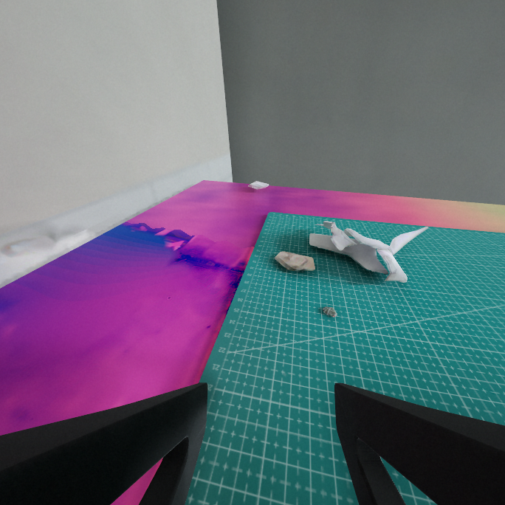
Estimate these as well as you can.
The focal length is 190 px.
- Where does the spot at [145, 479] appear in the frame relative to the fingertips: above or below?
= below
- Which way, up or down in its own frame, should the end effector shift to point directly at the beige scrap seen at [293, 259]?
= up
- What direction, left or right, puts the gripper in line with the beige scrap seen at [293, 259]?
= right
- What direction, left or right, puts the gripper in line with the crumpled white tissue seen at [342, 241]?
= right
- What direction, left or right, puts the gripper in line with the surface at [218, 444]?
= left
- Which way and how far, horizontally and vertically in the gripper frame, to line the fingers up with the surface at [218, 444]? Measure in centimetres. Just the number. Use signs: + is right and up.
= (-2.3, -3.1)
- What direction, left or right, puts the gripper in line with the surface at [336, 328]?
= right
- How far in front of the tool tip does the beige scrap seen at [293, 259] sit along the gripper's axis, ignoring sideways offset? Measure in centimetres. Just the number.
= 11.1
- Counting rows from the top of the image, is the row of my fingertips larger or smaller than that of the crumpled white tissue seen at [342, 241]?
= larger
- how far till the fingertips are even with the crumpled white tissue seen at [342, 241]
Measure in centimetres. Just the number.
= 10.3
